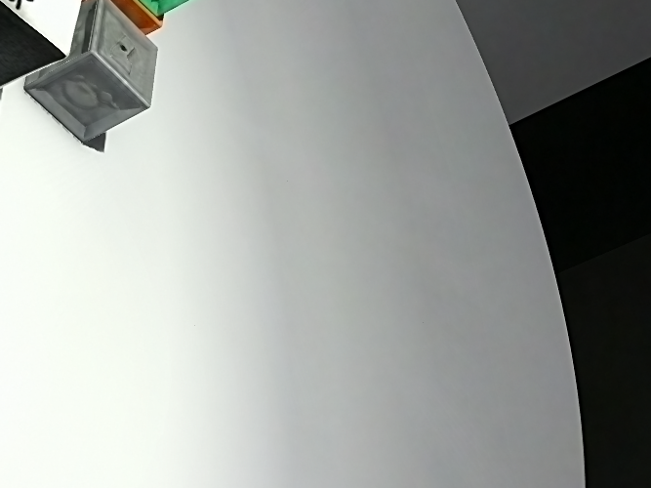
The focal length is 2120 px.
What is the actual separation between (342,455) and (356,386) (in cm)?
6.8

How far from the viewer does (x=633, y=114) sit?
2.185 m

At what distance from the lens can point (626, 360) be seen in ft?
6.836

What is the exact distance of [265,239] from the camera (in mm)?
1427

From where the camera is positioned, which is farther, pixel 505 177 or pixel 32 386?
pixel 505 177

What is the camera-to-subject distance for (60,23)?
1.158 m

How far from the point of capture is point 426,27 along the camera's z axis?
1796mm

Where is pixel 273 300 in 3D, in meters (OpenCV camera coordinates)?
(-0.034, 0.037, 1.405)

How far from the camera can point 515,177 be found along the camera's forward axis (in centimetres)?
183.6

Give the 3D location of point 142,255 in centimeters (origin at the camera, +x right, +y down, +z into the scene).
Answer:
(-11.1, 0.7, 129.3)

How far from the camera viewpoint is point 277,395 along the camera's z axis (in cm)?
136.2

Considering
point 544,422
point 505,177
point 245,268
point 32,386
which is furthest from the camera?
point 505,177

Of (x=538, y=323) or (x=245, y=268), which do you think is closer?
(x=245, y=268)

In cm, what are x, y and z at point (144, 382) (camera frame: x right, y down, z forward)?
(-10.6, 8.1, 124.3)

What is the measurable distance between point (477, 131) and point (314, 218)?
345 millimetres

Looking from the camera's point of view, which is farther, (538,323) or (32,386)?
(538,323)

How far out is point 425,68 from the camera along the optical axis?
176.1 centimetres

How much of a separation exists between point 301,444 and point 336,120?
0.314m

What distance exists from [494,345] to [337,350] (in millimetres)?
250

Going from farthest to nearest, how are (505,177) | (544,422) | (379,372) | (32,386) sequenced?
(505,177) → (544,422) → (379,372) → (32,386)

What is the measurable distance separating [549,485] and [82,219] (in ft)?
1.804

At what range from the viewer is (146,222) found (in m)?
1.311
